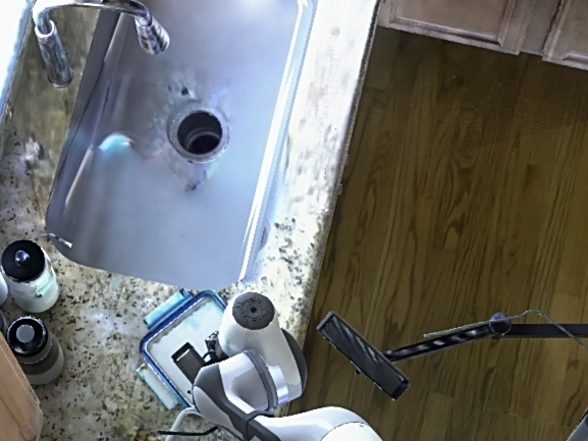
The direct distance between the surface at <587, 17> and the white bottle at pixel <45, 290> works out to 5 ft.
Measured point to point, the surface at <434, 10> and the black cycling squeeze bottle at pixel <45, 362> are 5 ft apart.
In this image, the surface at <434, 10> is behind the black cycling squeeze bottle at pixel <45, 362> by roughly 3 ft.
The direct distance between the surface at <14, 394> and the surface at <420, 347> works out to 3 ft.
The distance of the surface at <577, 2> from the surface at <9, 373> is about 6 ft.
Given the surface at <577, 2> and the white bottle at pixel <45, 290>, the farther one from the lens is the surface at <577, 2>.
The depth of the surface at <249, 356> is 11 ft.
Along the optical axis, the surface at <587, 17> lies beyond the surface at <420, 347> by 3 ft.
